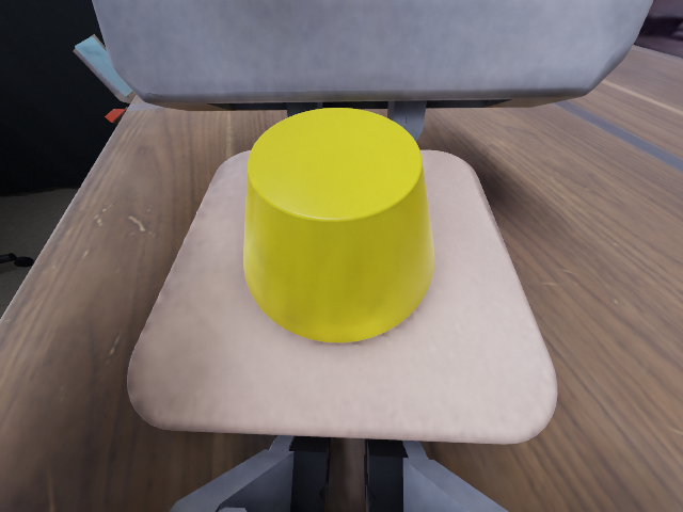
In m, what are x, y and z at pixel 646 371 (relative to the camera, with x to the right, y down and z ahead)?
(0.133, 0.051, 0.098)

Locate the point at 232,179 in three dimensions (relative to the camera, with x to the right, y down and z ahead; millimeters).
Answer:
(-40, -28, 82)

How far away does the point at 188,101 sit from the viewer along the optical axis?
0.317 ft

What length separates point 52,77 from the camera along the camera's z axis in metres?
1.087

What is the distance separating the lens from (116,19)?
0.273ft

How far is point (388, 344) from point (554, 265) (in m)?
0.136

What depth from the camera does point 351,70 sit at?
0.284 feet

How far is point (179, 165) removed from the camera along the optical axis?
18.6 cm

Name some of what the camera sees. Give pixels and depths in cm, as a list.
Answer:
- yellow cup [321, 209]: 3.3 cm

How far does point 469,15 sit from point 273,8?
0.069 m

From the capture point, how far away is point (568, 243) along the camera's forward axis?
0.137 metres

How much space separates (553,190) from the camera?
16.5 cm

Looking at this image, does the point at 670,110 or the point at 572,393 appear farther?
the point at 670,110

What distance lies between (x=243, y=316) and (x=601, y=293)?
6.84 inches

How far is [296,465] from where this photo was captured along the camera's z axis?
0.055m

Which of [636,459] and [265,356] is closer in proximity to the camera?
[265,356]

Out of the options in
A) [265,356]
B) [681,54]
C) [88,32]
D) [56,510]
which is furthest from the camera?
[88,32]

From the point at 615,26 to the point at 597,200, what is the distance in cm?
12.5
